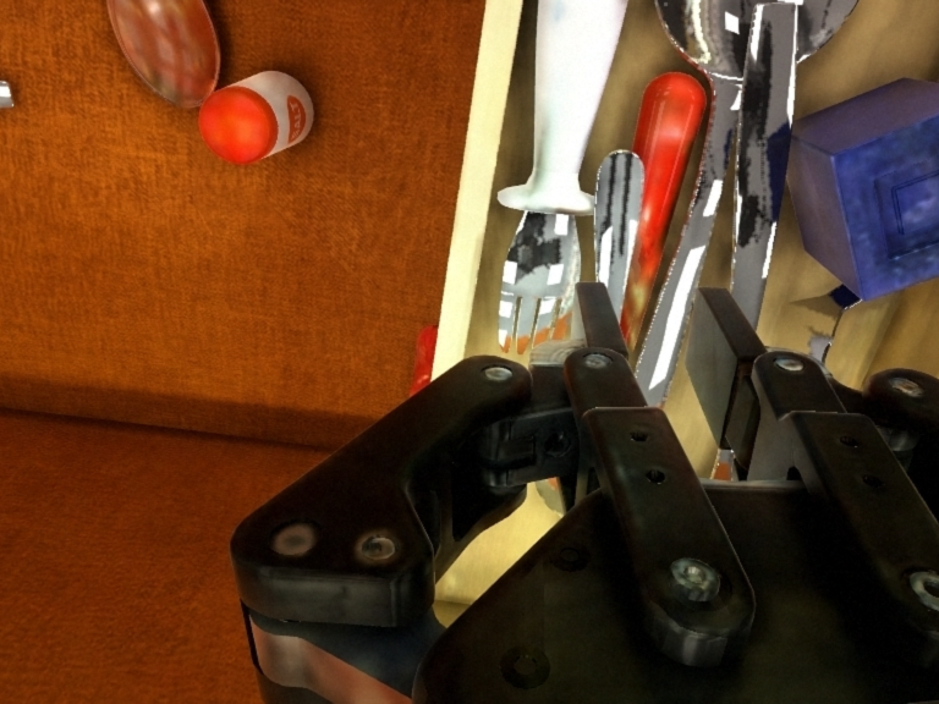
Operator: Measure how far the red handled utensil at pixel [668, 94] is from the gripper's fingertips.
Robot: Roughly 7.0 cm.
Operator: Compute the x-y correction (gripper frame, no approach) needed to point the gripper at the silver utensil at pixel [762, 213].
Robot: I'd say 4.0 cm right and 1.5 cm up.
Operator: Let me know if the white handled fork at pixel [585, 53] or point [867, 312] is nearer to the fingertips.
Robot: I'd say the white handled fork.
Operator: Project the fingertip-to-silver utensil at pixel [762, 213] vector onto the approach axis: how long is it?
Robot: The silver utensil at pixel [762, 213] is 4.3 cm ahead.
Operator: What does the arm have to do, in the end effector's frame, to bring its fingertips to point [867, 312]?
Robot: In gripper coordinates, the offset from the fingertips to point [867, 312] is 8.6 cm right, 2.4 cm down and 6.1 cm forward.
